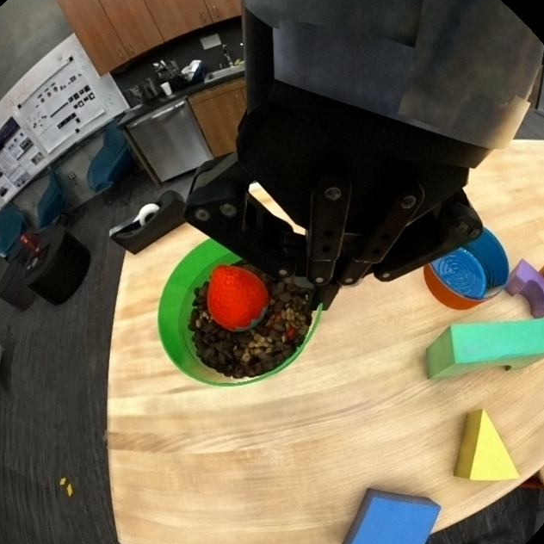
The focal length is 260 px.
forward reach from fingertips to the blue block at pixel <379, 519>: 3 inches
left or right from the jaws to the black tape dispenser at pixel <159, 223>: Left
range to the green block at pixel <491, 337> from gripper tips: 7 inches
the yellow triangular block at pixel <490, 450> left/right from fingers: 7 inches right
the blue block at pixel <379, 519> left-right offset relative to the gripper: 3 inches right
